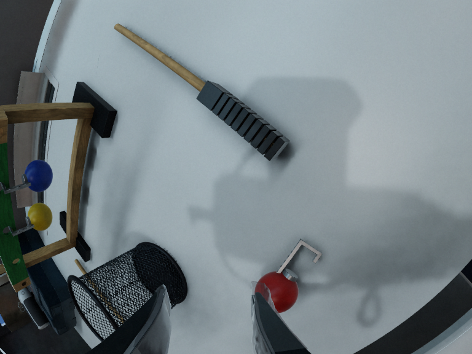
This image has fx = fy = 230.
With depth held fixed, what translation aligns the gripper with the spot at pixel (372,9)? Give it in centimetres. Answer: 10.6 to the right, then 16.2 up
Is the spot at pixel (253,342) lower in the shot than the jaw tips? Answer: yep
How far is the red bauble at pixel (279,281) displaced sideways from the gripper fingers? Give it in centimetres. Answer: 4.4 to the right
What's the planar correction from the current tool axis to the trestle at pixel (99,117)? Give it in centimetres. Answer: 13.6 to the left, then 8.6 up
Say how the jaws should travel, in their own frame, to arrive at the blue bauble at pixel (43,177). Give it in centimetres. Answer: 17.5 to the left, then 3.4 up, then 9.3 forward
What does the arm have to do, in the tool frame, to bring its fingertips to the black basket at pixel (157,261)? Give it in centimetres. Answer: 7.2 to the left, then 7.4 down, then 12.4 forward
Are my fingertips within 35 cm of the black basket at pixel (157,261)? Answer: yep
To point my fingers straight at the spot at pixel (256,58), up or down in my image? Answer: up
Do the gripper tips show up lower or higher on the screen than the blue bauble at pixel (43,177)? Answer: lower
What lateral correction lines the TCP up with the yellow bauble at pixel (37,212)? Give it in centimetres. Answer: 21.0 to the left
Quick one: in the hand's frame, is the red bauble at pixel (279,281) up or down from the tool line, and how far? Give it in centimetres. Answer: 3.0 down
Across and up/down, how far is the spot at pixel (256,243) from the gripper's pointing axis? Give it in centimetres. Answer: 3.1 to the right, then 1.8 down
